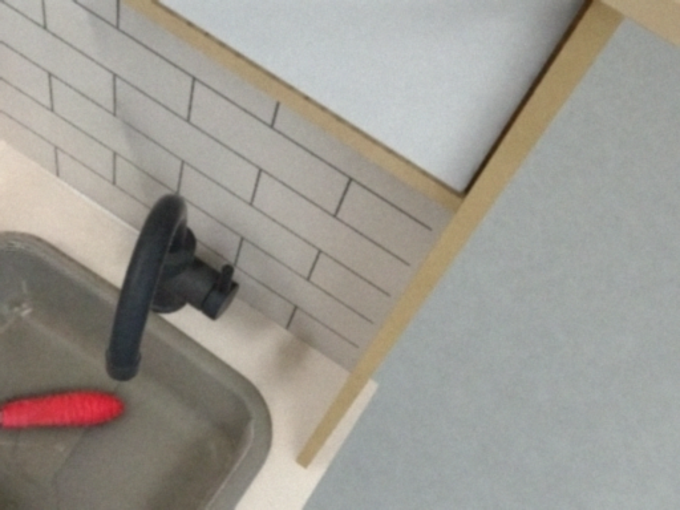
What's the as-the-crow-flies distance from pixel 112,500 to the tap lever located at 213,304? 154mm
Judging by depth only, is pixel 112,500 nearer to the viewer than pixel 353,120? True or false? False
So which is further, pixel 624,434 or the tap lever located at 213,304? Pixel 624,434
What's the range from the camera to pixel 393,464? 1240mm
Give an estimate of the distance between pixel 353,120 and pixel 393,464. 998mm
